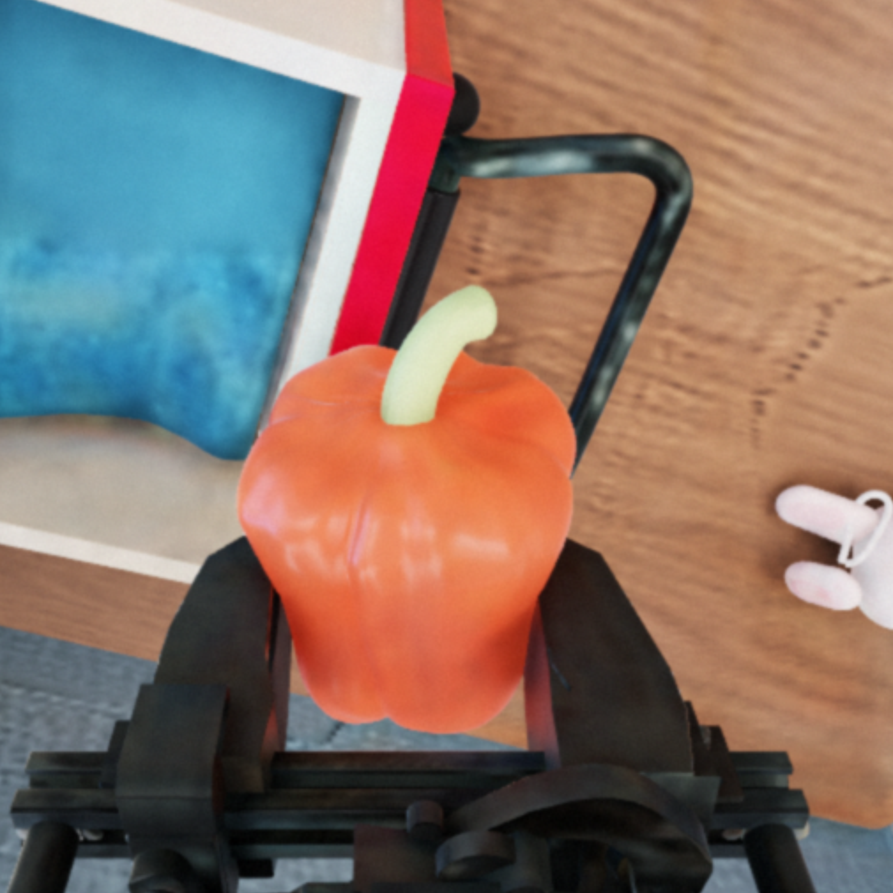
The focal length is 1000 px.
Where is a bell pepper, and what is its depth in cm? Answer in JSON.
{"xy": [386, 566], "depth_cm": 13.0}
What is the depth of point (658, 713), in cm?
12.6
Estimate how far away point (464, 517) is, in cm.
12.8
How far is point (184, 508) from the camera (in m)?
0.23
